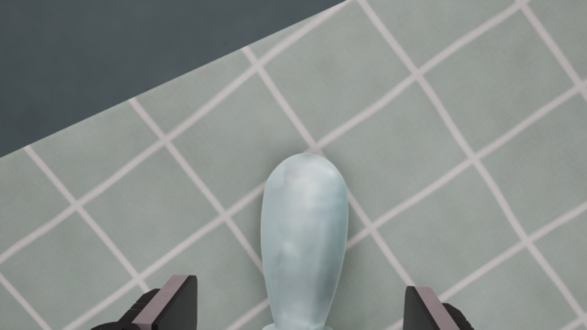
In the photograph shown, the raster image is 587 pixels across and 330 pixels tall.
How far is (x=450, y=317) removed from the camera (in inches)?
4.73

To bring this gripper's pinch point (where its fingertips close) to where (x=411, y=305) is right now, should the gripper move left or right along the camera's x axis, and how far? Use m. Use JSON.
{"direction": "right", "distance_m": 0.033}

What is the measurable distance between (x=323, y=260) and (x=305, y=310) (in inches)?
0.70

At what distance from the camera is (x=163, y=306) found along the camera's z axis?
4.74 inches

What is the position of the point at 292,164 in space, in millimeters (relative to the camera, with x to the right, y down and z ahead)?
(0, 0, 160)

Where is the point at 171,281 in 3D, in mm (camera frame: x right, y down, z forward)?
(-37, 35, 138)

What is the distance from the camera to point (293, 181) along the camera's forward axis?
15.5 centimetres

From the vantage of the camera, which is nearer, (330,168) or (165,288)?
(165,288)

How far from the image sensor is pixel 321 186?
15.5 cm

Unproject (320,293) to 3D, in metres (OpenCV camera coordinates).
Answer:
(0.009, 0.043, 0.153)

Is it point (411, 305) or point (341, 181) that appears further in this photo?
point (341, 181)

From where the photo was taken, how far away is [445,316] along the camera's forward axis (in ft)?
0.40

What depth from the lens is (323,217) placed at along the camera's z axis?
153 millimetres

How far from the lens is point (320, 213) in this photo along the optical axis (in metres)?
0.15

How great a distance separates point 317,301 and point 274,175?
0.150 ft

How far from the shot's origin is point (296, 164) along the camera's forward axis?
0.524 feet

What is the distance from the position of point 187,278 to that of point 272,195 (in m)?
0.04

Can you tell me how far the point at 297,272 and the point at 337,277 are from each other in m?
0.02

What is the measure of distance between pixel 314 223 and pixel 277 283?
0.080ft

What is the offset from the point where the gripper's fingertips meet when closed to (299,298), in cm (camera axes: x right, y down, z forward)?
(0.0, -0.2, 0.5)

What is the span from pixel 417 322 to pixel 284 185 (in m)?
0.06

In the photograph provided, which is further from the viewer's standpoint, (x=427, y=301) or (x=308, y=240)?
(x=308, y=240)

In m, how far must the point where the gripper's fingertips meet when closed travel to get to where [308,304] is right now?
0.006

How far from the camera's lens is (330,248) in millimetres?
154
